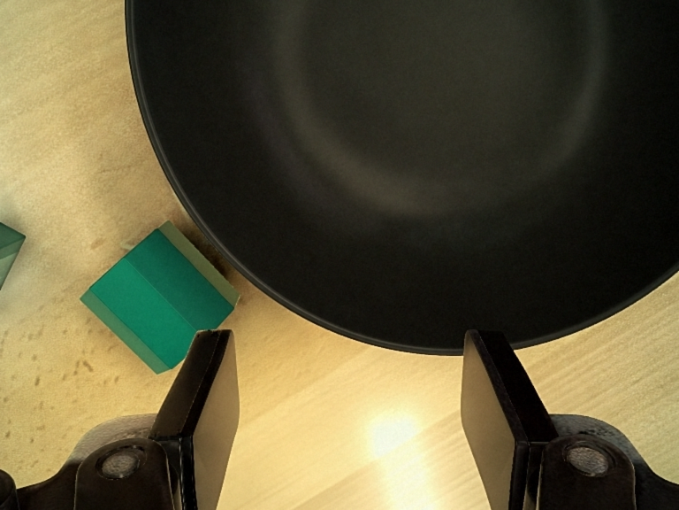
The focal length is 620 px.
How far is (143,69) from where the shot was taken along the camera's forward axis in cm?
15.4

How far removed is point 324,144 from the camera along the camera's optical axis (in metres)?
0.22

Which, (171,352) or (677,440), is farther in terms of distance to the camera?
(677,440)

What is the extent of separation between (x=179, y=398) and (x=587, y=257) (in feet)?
0.46

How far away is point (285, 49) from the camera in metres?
0.21

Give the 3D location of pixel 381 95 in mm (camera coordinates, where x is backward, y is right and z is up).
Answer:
(-215, 15, 56)

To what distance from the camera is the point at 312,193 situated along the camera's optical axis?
0.696ft

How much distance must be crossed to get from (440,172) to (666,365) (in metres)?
0.12

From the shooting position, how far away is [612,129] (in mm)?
206

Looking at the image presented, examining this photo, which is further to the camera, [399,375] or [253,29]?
[399,375]

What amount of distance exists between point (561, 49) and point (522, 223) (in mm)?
61

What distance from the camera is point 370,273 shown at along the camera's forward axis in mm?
201

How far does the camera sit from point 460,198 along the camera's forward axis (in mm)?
222

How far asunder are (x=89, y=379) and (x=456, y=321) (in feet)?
0.49

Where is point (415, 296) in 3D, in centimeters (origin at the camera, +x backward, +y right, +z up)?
(-19.6, 2.4, -1.3)

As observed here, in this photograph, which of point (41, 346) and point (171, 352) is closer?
point (171, 352)

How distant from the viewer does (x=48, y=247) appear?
23.0 centimetres
